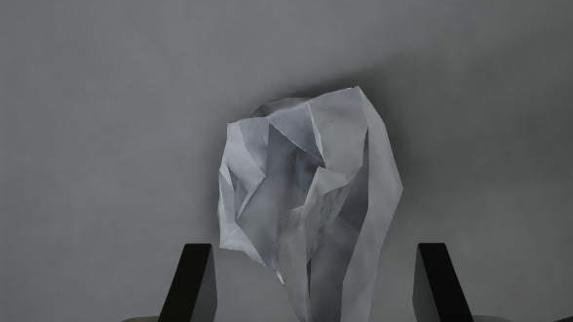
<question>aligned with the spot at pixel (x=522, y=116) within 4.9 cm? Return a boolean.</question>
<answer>false</answer>
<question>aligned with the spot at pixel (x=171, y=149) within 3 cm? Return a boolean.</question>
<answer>false</answer>
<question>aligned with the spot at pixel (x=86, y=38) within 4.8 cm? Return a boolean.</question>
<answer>false</answer>
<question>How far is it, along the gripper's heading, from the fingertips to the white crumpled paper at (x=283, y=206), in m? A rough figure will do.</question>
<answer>Approx. 0.03 m.</answer>
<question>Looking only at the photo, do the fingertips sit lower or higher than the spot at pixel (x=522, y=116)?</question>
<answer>In the photo, the fingertips appear lower than the spot at pixel (x=522, y=116).</answer>
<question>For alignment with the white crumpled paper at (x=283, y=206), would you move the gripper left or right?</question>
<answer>Left.</answer>
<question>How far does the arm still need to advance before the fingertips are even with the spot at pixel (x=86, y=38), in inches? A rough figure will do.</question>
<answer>About 3 in, forward only.</answer>
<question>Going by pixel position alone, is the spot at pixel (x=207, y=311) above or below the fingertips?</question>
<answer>The spot at pixel (x=207, y=311) appears below the fingertips in the picture.</answer>
